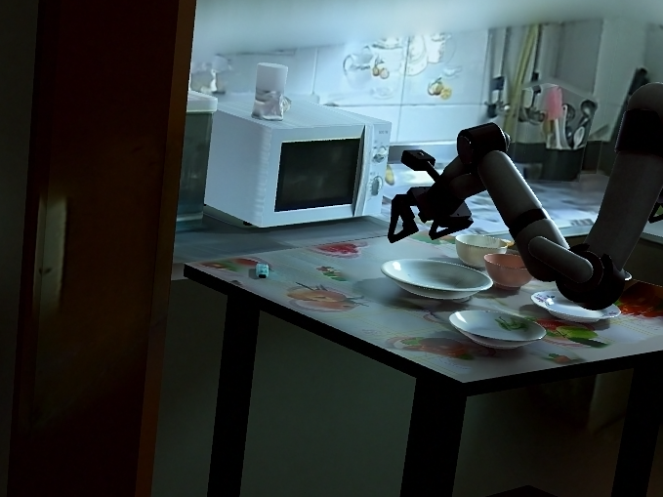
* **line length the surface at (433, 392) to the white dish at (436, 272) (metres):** 0.51
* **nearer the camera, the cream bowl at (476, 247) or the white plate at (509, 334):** white plate
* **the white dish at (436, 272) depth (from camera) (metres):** 2.67
